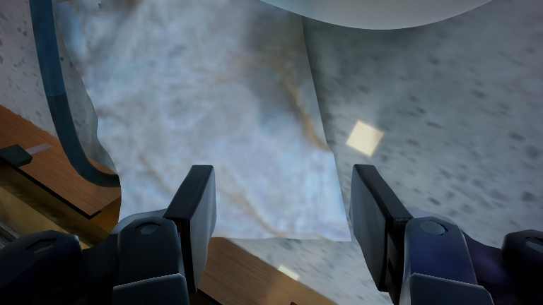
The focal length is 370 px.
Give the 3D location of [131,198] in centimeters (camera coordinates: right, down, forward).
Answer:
(-7.6, 2.5, 20.0)

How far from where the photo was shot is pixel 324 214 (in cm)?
16.4

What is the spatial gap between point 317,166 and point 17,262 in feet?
0.366

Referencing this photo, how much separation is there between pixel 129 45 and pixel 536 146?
16.7 centimetres

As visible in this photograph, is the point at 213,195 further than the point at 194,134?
No

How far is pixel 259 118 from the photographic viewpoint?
15.9cm

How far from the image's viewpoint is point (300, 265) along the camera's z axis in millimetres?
183

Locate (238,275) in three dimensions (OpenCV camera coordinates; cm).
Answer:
(-13.1, 49.1, 146.9)

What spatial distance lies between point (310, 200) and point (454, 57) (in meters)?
0.079

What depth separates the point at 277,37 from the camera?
139 millimetres

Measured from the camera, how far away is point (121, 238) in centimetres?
7.4

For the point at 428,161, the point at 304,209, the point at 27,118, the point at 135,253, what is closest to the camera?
the point at 135,253

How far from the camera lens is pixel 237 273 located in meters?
1.467

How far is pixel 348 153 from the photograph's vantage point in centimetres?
15.3

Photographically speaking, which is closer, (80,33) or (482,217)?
(482,217)

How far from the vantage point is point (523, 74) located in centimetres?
12.2

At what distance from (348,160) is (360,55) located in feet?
0.141
